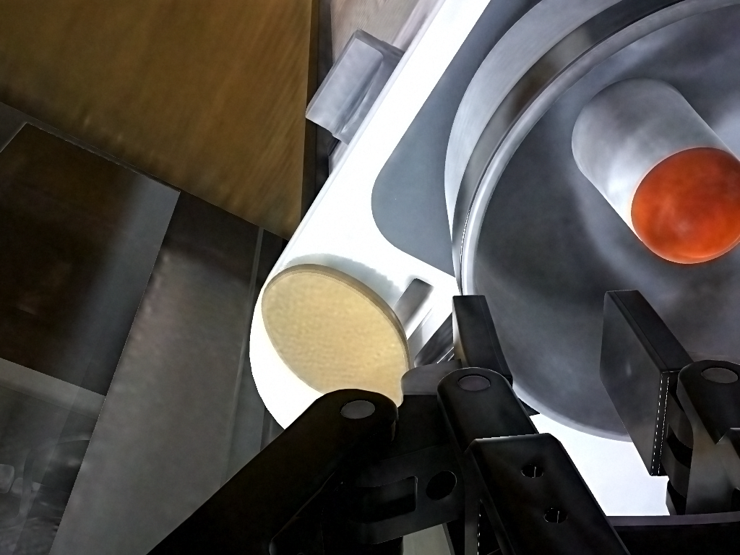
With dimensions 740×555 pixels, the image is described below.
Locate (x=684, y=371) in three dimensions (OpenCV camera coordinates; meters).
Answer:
(0.051, 0.015, 0.128)

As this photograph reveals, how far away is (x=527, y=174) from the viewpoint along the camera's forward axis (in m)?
0.239

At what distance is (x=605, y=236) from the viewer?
252 mm

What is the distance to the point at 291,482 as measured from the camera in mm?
104

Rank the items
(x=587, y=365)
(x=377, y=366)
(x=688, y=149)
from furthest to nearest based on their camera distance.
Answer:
(x=377, y=366) > (x=587, y=365) > (x=688, y=149)

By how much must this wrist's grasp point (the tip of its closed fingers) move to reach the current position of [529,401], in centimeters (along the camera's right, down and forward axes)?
(0.5, 2.1, 3.9)

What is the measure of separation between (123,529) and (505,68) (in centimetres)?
49.8

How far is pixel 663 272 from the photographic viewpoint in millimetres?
260

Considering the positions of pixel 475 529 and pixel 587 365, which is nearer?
pixel 475 529

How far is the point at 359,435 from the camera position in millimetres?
113

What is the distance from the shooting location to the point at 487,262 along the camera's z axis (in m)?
0.250

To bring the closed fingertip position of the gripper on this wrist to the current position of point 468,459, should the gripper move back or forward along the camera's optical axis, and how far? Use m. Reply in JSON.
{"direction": "back", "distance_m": 0.067}

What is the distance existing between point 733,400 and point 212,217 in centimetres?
90.9

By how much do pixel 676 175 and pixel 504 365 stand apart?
3.01 inches

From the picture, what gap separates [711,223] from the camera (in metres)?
0.181

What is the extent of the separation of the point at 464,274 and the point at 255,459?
92 mm

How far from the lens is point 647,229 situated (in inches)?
7.45

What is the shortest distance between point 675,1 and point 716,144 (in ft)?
0.144

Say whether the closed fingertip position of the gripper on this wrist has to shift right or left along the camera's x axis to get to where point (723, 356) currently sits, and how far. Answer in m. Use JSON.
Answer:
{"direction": "right", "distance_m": 0.027}

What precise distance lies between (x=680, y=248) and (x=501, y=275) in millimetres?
73

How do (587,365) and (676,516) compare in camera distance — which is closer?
(676,516)

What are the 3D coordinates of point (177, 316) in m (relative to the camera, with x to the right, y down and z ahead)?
(-0.195, 0.040, 0.800)

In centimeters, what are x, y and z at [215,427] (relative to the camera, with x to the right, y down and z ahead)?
(-13.8, 13.4, 70.7)

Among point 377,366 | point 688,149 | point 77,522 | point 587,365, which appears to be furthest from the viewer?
point 77,522

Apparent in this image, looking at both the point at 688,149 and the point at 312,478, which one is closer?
the point at 312,478

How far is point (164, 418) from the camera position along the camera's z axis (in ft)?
2.244

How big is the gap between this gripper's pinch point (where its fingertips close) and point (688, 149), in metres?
0.059
